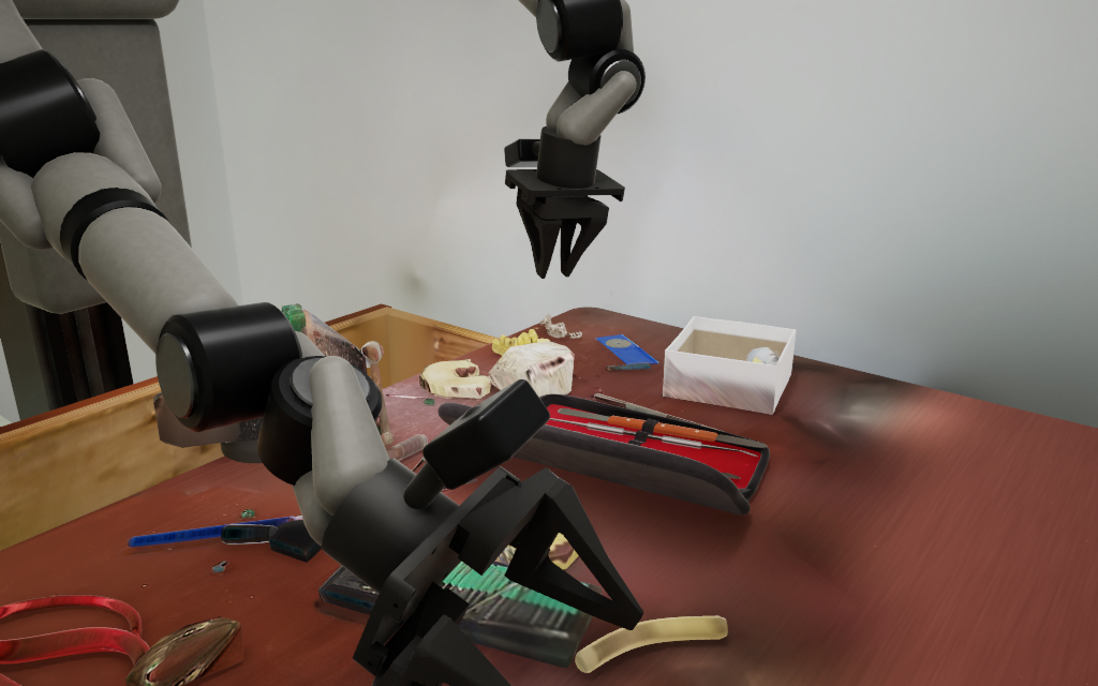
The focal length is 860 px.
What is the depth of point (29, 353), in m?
0.983
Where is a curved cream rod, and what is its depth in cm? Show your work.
Pixel: (701, 625)
Edges: (574, 657), (725, 618)
Size in pixels = sqrt((725 - 574)**2 + (657 - 618)**2) = 156 px
Physical size ~ 8.6 cm
Distance = focal length * physical size / size in pixels = 860 * 8.6 / 156 = 47.4 cm
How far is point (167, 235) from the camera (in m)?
0.527
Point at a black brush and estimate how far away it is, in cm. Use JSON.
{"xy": [288, 532], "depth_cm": 54.3}
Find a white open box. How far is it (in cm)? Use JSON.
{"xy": [705, 364], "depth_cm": 73.2}
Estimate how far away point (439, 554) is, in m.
0.405
